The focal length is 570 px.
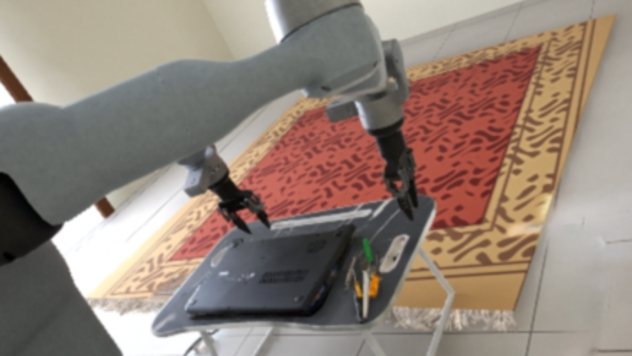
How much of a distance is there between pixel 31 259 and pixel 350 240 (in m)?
0.69

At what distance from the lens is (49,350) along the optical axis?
672 millimetres

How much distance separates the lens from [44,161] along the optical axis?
19.54 inches

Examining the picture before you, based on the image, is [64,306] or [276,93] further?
[64,306]

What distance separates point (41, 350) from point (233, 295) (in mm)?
561

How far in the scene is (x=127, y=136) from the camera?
51.3 cm

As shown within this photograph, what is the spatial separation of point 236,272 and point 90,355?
573 millimetres

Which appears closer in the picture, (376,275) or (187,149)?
(187,149)

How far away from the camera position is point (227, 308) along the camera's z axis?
1175 millimetres

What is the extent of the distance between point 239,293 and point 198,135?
72.8cm

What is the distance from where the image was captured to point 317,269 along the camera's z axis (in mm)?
1140

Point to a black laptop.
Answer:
[282, 278]

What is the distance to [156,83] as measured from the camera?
1.711 feet

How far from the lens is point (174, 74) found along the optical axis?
52.4 centimetres

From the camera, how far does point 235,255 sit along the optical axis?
1.35 m

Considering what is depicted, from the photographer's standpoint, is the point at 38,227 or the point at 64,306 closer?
the point at 38,227

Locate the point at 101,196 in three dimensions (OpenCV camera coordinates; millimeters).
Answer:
(-199, 17, 544)

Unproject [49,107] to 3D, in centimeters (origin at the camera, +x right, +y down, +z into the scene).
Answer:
(-23.7, -6.2, 52.5)
